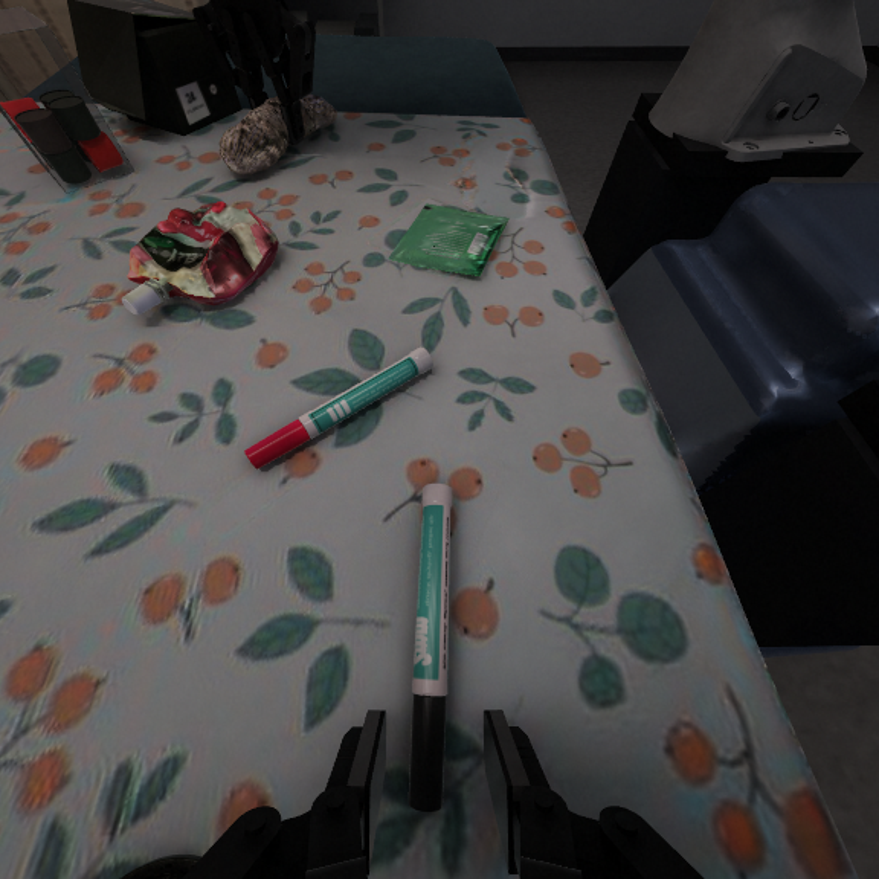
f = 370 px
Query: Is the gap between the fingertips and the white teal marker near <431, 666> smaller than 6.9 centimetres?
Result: Yes
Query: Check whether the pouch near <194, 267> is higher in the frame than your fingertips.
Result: Yes
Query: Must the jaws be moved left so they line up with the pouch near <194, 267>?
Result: Yes
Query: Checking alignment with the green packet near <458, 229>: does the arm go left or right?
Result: Right
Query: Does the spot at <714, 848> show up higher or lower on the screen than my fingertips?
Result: Lower
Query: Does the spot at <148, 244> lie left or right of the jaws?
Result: Left
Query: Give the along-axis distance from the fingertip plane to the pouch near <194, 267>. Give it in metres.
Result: ~0.133 metres
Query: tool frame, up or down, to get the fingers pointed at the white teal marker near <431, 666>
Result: Up
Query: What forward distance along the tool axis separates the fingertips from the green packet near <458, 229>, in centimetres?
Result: ~18.2 centimetres
